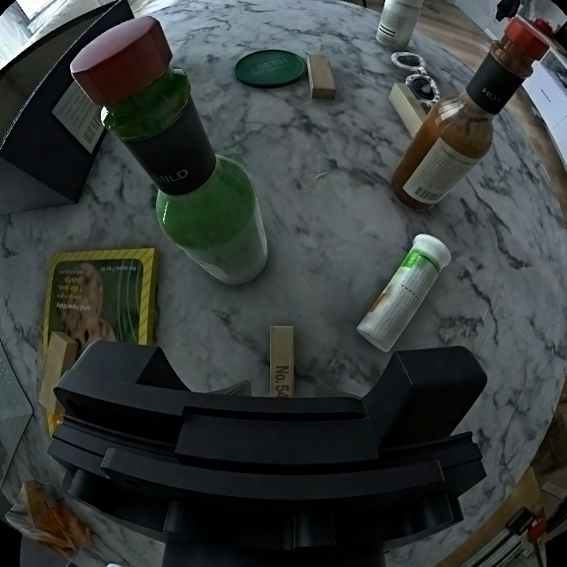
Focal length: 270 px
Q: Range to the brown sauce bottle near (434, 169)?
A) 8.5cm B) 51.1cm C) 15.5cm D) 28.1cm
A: C
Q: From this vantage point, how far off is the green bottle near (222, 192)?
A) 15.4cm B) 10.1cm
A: B
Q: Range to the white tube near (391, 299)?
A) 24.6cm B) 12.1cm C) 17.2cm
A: C
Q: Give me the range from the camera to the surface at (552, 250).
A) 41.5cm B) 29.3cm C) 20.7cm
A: C
